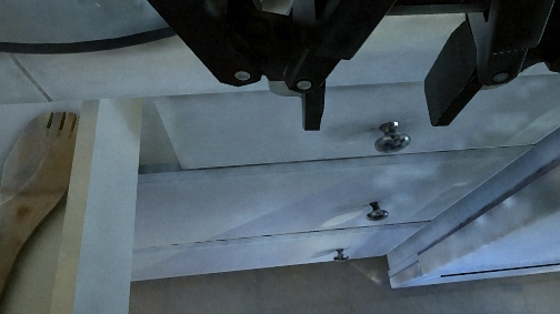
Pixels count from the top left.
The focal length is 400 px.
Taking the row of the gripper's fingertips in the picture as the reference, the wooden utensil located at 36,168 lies below it.
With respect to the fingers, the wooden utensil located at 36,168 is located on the left.
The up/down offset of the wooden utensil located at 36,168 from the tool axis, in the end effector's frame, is 3 centimeters up.
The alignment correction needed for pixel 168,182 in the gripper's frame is 16 centimeters to the left and 4 centimeters up.
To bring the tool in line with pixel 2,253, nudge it left.
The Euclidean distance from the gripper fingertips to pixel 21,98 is 21 centimeters.
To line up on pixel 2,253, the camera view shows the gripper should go down.
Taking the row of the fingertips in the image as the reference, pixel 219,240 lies below it.
